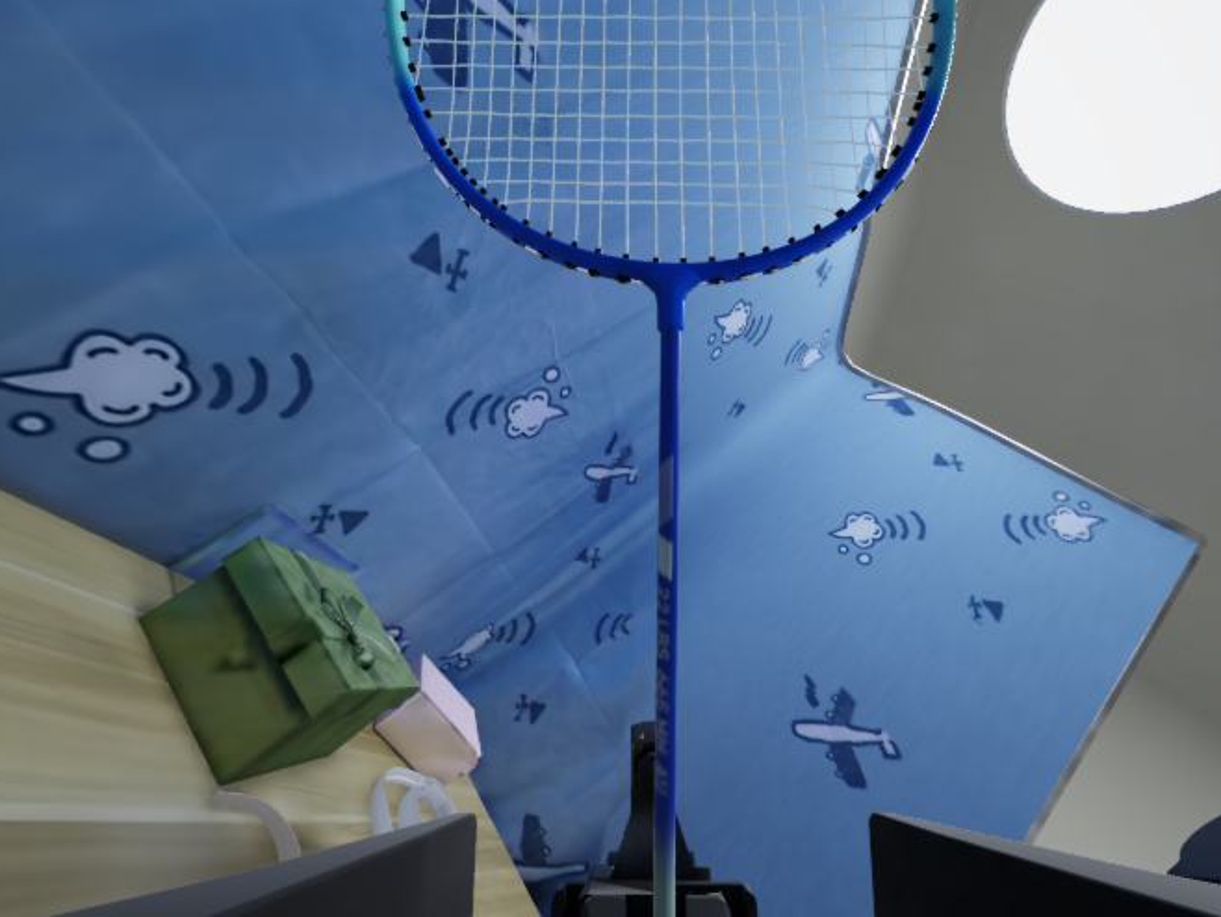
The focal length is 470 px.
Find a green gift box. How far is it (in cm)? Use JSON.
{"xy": [240, 710], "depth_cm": 34.6}
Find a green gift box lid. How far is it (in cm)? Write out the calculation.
Location: (292, 600)
Opposite edges: (266, 538), (371, 710)
Size in the image = sqrt((371 - 266)**2 + (710 - 538)**2) = 202 px
Actual size ~ 17.4 cm
Distance from the camera = focal length * actual size / size in the image = 470 * 17.4 / 202 = 40.5 cm
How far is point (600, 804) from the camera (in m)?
0.697
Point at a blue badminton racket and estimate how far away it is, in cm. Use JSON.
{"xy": [676, 281], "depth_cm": 16.1}
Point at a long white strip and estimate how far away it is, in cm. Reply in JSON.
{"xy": [411, 810], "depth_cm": 48.7}
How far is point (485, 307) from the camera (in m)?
0.512
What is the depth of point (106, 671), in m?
0.313
